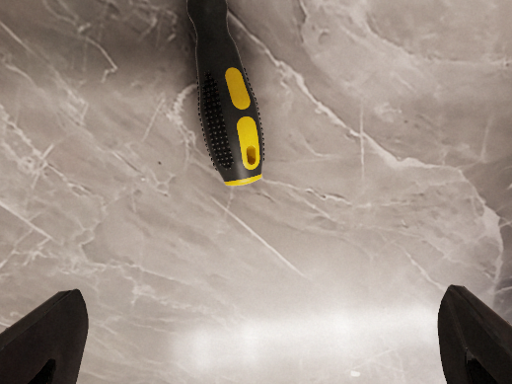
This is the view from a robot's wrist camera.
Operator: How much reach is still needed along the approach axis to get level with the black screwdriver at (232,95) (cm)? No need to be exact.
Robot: 9 cm
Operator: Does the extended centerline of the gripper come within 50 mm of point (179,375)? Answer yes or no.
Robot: no
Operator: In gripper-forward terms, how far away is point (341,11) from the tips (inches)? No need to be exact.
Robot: 5 in
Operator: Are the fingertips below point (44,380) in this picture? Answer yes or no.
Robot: no
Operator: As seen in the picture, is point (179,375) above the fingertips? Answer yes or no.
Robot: no
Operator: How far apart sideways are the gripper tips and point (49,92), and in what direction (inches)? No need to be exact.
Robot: left: 4 in
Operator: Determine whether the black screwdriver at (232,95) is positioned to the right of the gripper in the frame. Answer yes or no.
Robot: no
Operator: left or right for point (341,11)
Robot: right
